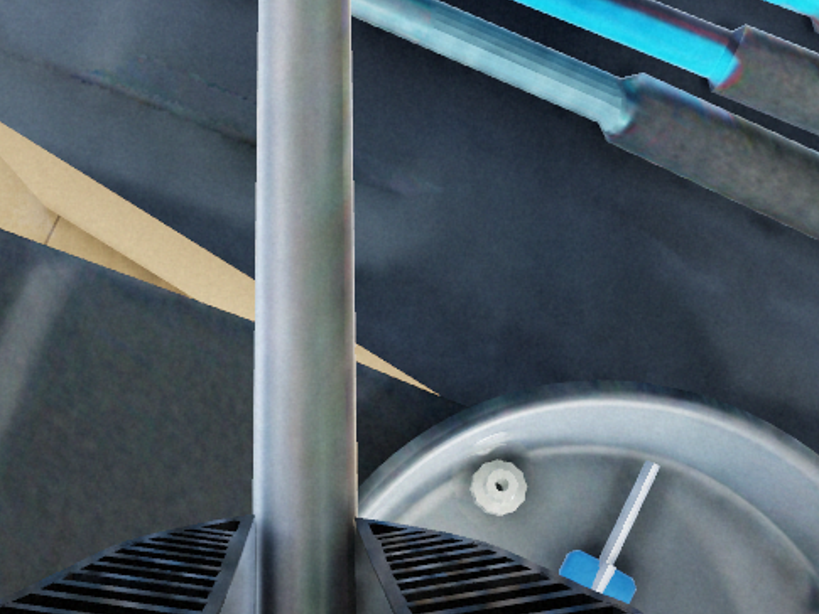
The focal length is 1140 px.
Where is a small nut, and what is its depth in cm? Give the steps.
Position in the image: (492, 501)
Opposite edges: (479, 468), (518, 507)
Size in pixels = sqrt((518 - 479)^2 + (507 - 468)^2) = 55 px
True size ≈ 1.4 cm
Depth = focal length * true size / size in pixels = 1140 * 1.4 / 55 = 29.0 cm
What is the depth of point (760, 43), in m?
0.419
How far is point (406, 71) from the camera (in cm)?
44.8
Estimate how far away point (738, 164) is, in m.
0.405
